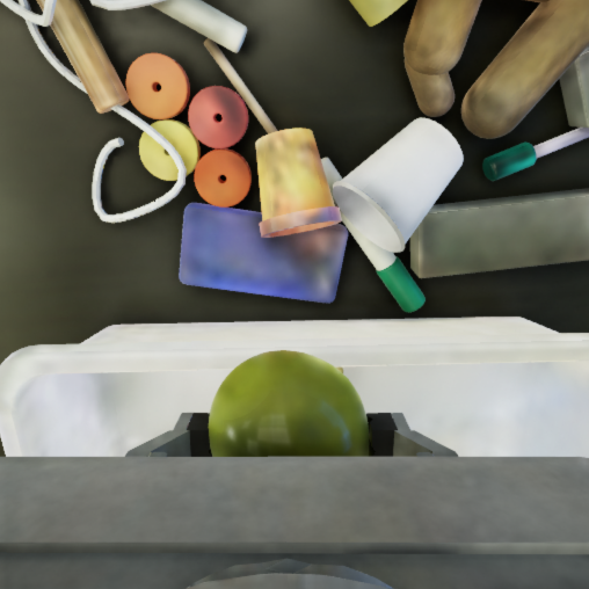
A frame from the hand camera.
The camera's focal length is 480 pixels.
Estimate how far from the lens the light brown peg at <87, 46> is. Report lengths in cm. Judging by eye, the light brown peg at <87, 46> is 26.8 cm from the camera.
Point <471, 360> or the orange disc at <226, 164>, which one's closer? Between the orange disc at <226, 164> and point <471, 360>, the one that comes first in depth is point <471, 360>.
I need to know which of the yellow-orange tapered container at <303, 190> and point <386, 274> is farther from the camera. When the yellow-orange tapered container at <303, 190> and point <386, 274> are compared by camera distance, the farther is point <386, 274>.
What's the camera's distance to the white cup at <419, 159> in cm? Measured from the camera, the white cup at <419, 159> is 27.0 cm away.
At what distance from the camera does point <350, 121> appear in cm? From where the picture was taken, point <350, 121> is about 30.7 cm away.
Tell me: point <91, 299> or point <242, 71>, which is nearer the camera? Looking at point <91, 299> and point <242, 71>, what sits nearer the lens is point <242, 71>.
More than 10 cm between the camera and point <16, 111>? Yes
